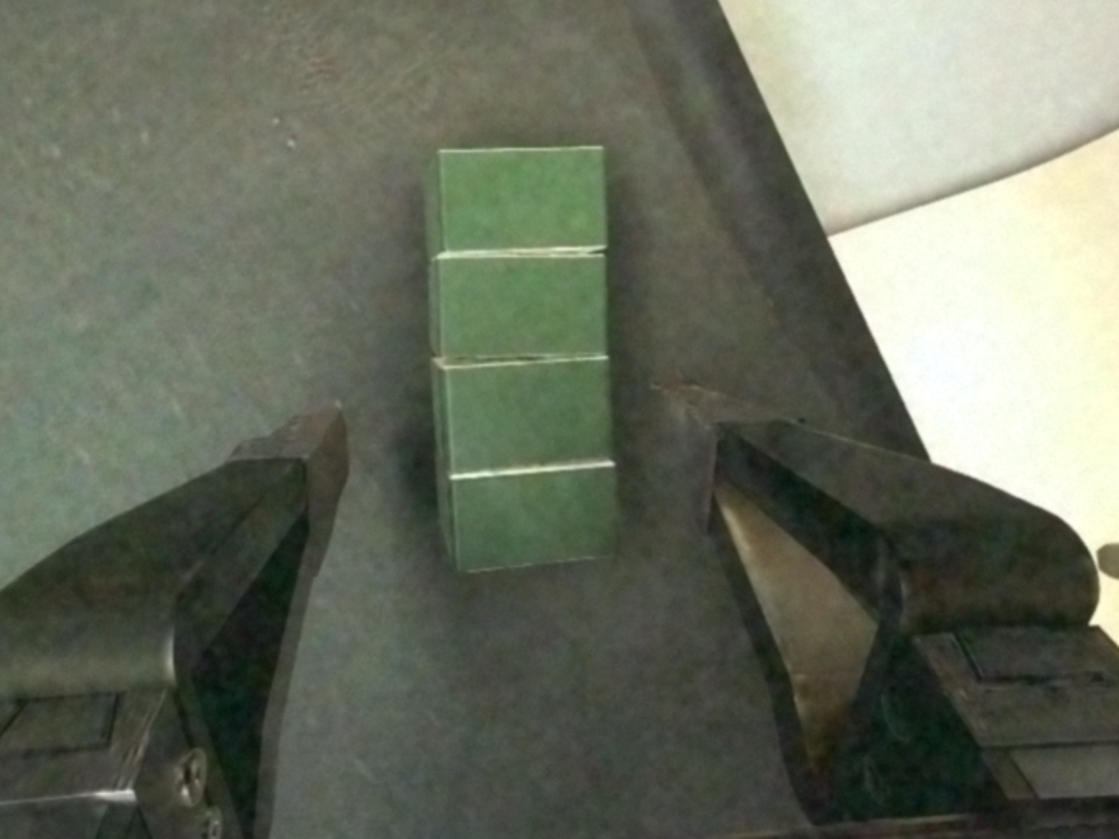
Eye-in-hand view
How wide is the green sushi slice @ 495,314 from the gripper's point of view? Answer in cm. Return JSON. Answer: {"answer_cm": 2.1}
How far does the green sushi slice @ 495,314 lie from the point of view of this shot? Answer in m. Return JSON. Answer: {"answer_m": 0.149}
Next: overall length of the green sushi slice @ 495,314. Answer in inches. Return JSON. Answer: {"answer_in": 1.5}
